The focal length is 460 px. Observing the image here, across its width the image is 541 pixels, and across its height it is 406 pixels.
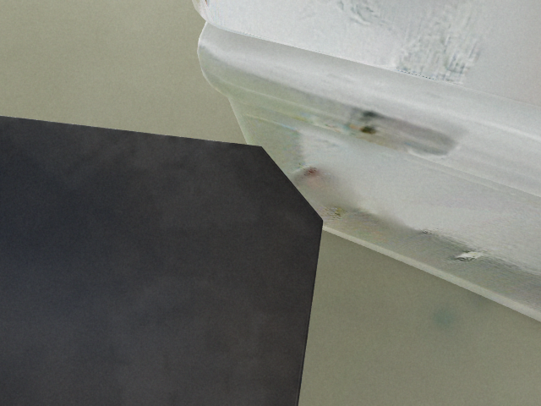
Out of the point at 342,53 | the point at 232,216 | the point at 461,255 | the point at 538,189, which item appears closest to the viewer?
the point at 538,189

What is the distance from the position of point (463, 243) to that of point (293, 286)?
8.67 inches

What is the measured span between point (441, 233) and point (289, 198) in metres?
0.190

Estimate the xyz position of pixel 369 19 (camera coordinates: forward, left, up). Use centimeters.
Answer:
(30.7, -6.5, 12.1)

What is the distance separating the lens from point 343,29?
0.323 m

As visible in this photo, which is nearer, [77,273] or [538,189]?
[538,189]

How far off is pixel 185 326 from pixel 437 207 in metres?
0.250

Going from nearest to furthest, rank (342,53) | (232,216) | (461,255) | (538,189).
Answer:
(538,189) < (342,53) < (232,216) < (461,255)

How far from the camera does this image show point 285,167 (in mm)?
499

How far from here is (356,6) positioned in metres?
0.302

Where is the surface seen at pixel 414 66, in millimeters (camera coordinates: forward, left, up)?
(329, -101, 96)

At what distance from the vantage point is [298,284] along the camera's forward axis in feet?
1.150

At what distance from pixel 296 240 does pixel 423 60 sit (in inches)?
6.27

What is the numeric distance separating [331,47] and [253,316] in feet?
0.678

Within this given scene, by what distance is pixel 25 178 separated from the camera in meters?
0.402

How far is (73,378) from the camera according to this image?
329mm

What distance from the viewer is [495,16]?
270 mm

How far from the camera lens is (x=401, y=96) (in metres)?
0.351

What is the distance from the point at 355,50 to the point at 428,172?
117 millimetres

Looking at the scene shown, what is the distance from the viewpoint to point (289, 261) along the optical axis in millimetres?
359

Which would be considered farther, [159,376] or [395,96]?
[395,96]

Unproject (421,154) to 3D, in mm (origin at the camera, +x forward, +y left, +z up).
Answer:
(342, -110, 36)
